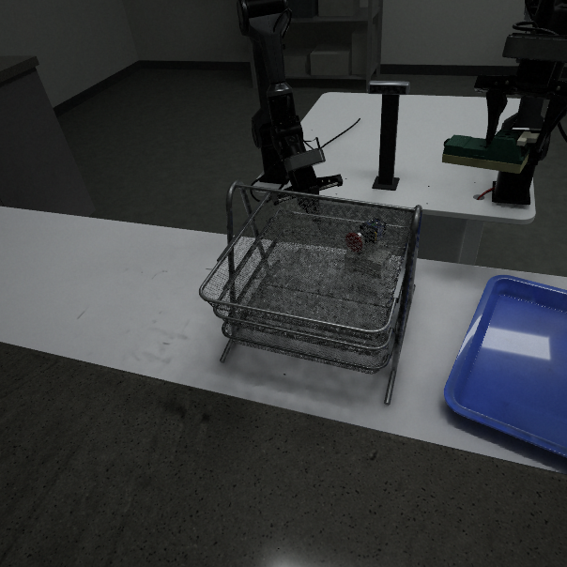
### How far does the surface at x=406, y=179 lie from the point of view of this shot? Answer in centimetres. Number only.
116.9

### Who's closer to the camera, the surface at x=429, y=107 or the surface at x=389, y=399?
surface at x=389, y=399

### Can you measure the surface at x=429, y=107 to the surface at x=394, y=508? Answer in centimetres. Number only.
134.9

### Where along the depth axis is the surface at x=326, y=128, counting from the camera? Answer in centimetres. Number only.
145.1

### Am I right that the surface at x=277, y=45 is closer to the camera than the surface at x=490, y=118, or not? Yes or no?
no

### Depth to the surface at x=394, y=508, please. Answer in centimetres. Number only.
48.5

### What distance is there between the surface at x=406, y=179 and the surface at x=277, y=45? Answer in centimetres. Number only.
45.6

